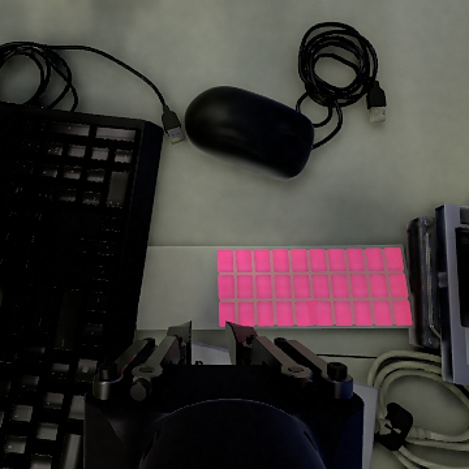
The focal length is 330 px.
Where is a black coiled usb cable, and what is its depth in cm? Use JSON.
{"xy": [374, 94], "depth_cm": 29.8}
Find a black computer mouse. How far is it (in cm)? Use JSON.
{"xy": [254, 136], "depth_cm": 26.5}
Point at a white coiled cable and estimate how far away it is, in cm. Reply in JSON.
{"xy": [390, 426], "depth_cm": 23.1}
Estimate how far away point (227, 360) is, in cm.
23.6
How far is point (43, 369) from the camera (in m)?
0.238
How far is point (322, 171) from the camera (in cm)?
29.5
